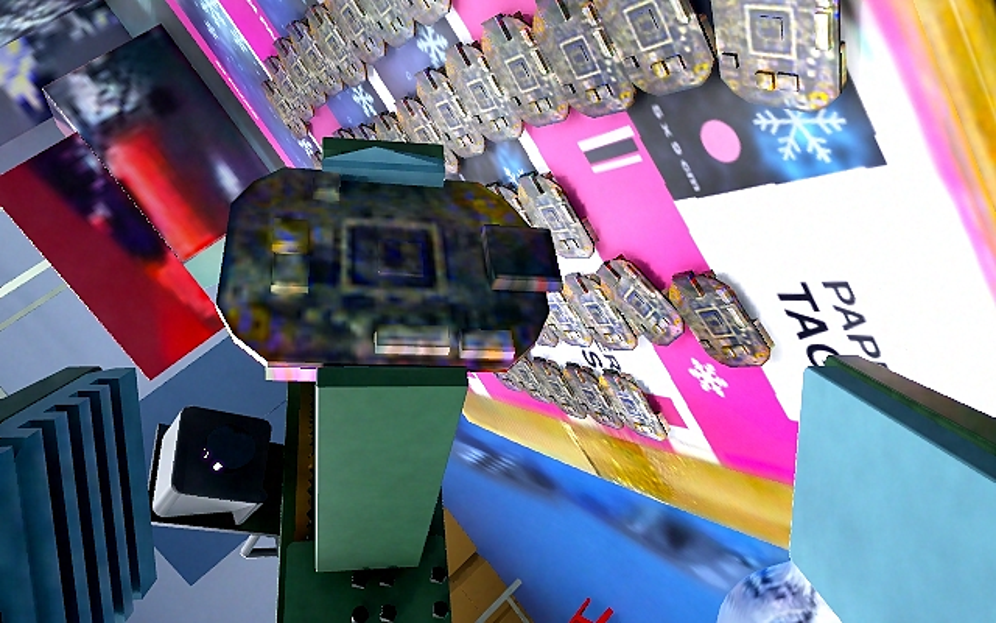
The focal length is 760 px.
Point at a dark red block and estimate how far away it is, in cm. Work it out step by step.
Position in the image: (139, 130)
Opposite edges: (113, 176), (217, 100)
Apparent span = √((217 - 113)² + (176 - 100)²) = 129 px
Actual span ≈ 16.9 cm
Depth = focal length · actual span / apparent span = 760 · 16.9 / 129 = 99.6 cm
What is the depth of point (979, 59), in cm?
22.3
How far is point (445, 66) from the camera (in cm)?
43.5
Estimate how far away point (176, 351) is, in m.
1.01
